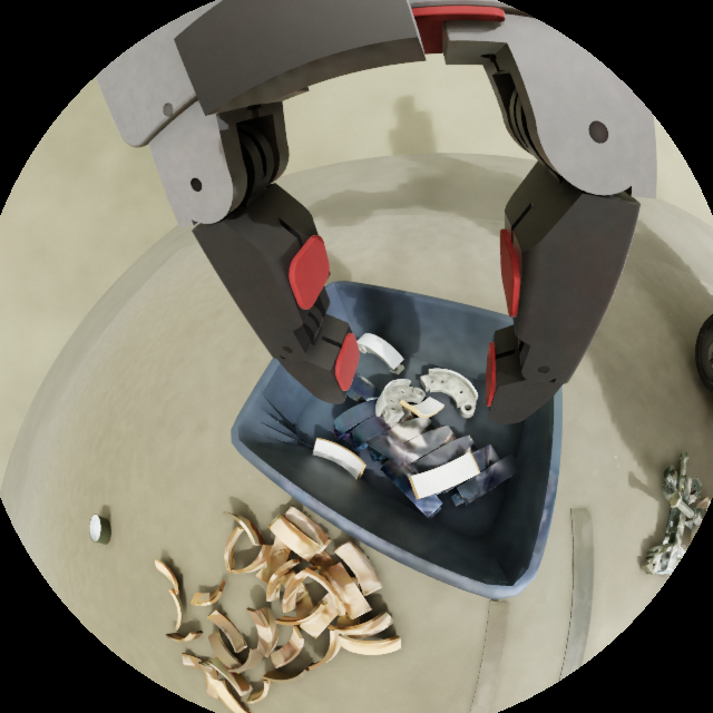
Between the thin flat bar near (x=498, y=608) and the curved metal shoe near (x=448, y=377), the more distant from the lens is the curved metal shoe.
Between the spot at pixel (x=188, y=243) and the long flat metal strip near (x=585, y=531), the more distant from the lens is the spot at pixel (x=188, y=243).
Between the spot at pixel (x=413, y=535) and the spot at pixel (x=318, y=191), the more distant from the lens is the spot at pixel (x=318, y=191).
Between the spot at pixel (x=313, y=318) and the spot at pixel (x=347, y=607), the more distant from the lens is the spot at pixel (x=347, y=607).
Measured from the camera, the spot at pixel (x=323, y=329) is 16.3 cm away.
